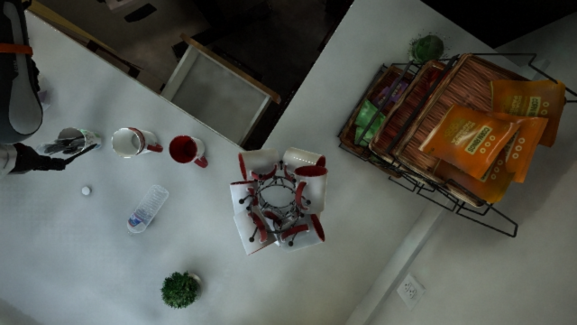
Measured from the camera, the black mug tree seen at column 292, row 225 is 790 mm away.
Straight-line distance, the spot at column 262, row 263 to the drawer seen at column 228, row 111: 596 mm.
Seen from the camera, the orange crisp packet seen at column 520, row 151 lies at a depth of 648 mm.
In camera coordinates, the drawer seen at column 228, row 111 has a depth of 1248 mm.
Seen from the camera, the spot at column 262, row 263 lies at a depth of 1117 mm.
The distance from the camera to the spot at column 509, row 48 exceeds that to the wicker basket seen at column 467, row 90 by 506 mm.
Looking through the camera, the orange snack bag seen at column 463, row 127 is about 696 mm away.
